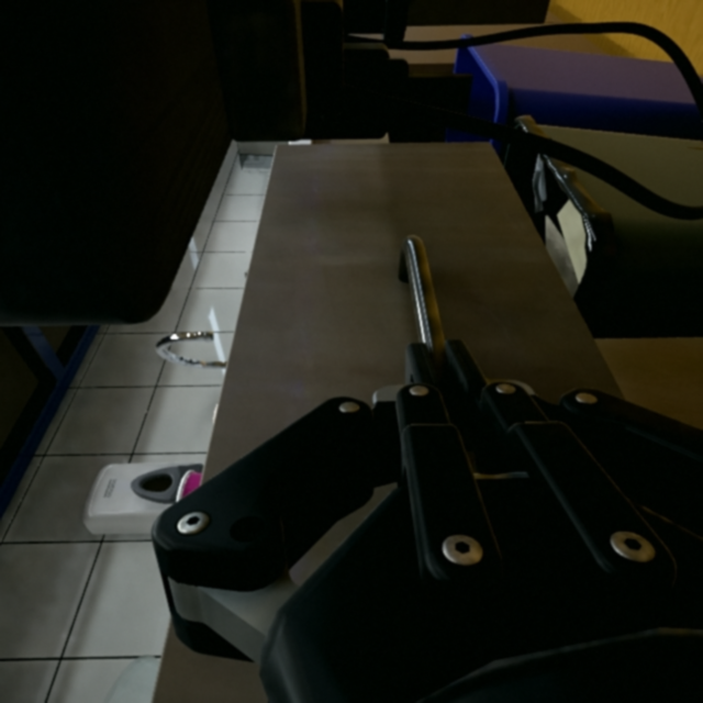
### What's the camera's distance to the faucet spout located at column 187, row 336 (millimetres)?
990 millimeters.

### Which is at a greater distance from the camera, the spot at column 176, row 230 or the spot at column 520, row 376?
The spot at column 520, row 376.

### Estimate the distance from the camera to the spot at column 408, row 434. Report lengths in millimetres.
101 millimeters.

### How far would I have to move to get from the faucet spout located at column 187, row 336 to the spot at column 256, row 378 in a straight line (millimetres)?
849 millimeters.

